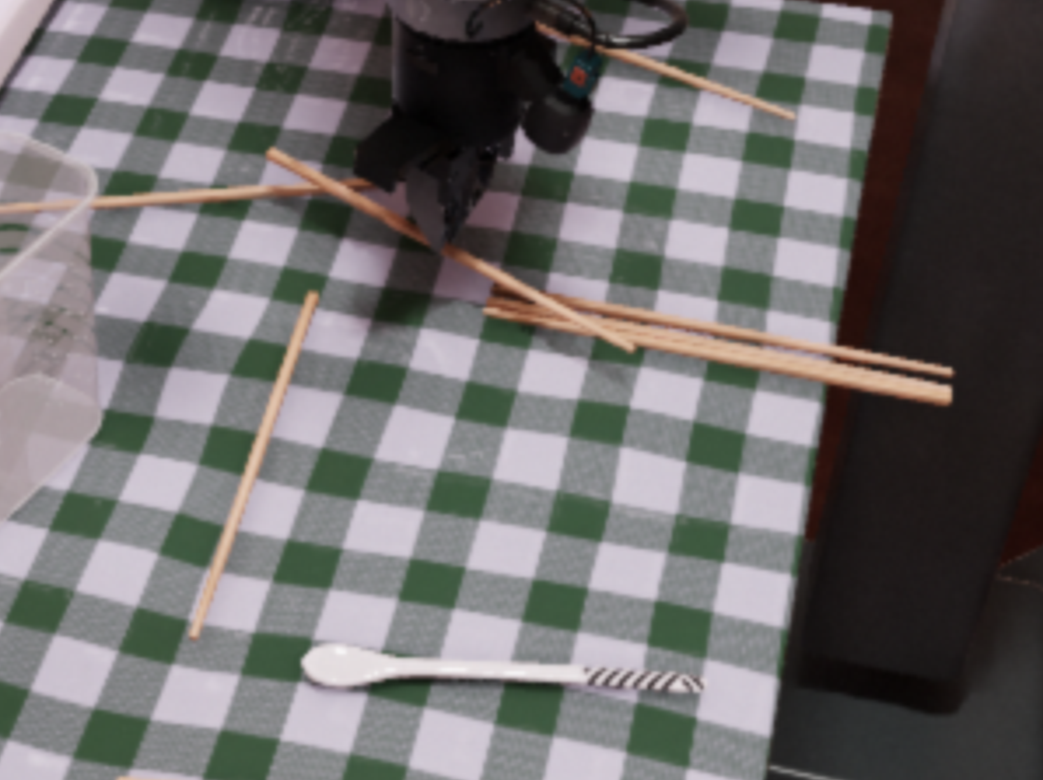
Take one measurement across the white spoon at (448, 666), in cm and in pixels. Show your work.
Actual size ≈ 15.0 cm
Edges: (301, 663), (633, 670)
Size in the image = sqrt((633 - 301)^2 + (670 - 663)^2) = 332 px
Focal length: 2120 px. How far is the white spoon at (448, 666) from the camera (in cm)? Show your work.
Depth = focal length * actual size / size in the image = 2120 * 15.0 / 332 = 95.8 cm
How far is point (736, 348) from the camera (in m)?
1.106
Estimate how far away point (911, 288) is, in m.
1.354
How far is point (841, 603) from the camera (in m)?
1.569
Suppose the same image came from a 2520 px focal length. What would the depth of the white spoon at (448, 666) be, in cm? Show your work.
Depth = focal length * actual size / size in the image = 2520 * 15.0 / 332 = 113.9 cm
